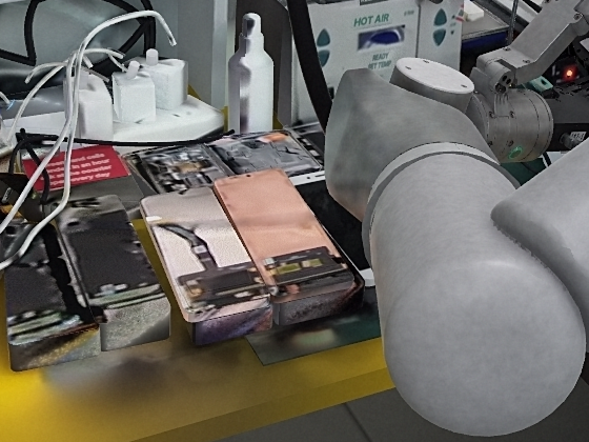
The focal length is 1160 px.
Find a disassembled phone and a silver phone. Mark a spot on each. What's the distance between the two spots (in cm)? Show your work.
Disassembled phone: at (104, 266), depth ≈ 94.7 cm
Silver phone: at (229, 275), depth ≈ 93.1 cm
Difference across the image ≈ 10.2 cm
Depth difference = 94.7 - 93.1 = 1.6 cm
Distance = √(difference across the image² + depth difference²) = √(10.2² + 1.6²) = 10.3 cm
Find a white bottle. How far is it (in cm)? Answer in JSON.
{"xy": [242, 84], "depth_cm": 112.6}
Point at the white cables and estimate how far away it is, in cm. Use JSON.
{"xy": [84, 42], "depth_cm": 105.1}
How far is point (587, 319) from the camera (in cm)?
50.0
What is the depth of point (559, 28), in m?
0.86
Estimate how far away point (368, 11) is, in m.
1.14
